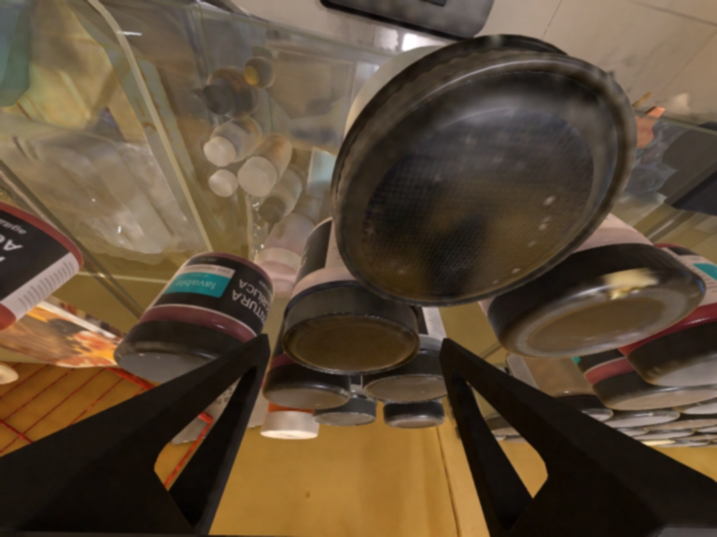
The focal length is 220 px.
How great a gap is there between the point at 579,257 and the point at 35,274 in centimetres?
28.3

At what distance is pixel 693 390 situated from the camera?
5.87 inches

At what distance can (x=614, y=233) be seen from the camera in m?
0.082

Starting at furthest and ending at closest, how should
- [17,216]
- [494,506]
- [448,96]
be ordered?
[17,216] > [494,506] > [448,96]

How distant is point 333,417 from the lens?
214 mm

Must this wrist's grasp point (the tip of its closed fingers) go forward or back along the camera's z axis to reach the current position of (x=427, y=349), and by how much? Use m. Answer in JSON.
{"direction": "forward", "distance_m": 0.026}

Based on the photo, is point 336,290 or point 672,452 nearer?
point 336,290

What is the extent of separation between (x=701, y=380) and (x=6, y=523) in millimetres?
285

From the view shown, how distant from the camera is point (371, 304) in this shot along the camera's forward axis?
0.087 m

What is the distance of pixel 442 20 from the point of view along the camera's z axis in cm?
59.5

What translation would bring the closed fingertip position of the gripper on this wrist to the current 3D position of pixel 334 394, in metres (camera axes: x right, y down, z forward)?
(-0.016, 0.053, 0.046)

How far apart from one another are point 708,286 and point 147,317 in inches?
12.43

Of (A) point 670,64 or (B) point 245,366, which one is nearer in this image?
(B) point 245,366

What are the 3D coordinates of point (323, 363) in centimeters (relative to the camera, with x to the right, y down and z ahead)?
(-1.9, 5.1, 11.6)

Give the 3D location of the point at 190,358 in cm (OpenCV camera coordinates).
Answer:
(-8.7, 4.7, 11.3)

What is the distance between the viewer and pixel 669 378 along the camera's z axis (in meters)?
0.132

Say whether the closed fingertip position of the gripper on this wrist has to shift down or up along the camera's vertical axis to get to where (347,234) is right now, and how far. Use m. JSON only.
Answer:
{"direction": "up", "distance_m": 0.049}

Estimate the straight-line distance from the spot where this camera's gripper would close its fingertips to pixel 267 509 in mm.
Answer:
322

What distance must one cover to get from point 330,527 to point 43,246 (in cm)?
39.3

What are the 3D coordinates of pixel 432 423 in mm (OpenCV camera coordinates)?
(82, 172, 241)

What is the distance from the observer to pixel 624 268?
0.233 ft

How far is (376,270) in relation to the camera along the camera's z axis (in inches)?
2.58

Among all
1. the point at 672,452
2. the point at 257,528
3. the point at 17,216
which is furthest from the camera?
the point at 672,452

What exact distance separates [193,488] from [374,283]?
3.60 inches

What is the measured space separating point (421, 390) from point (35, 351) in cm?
43.9

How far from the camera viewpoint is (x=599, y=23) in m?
0.727

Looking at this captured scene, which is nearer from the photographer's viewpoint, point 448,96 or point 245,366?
point 448,96
